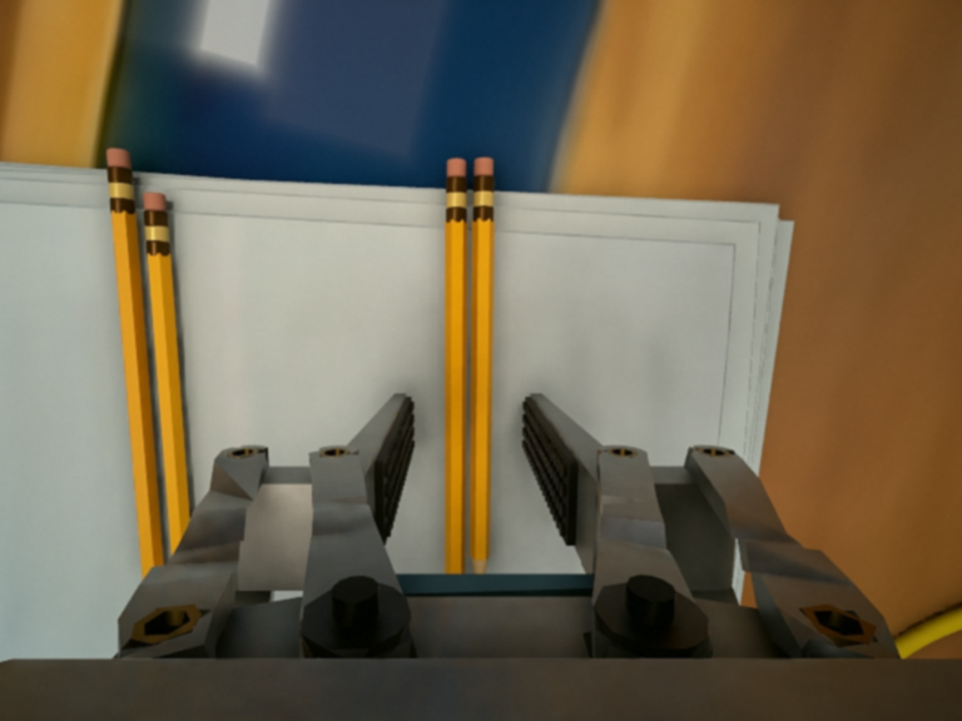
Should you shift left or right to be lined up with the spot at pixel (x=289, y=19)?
Left.
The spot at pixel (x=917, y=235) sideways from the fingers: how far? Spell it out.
Right: seventeen centimetres.
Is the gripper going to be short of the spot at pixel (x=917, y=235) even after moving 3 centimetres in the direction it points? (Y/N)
N.
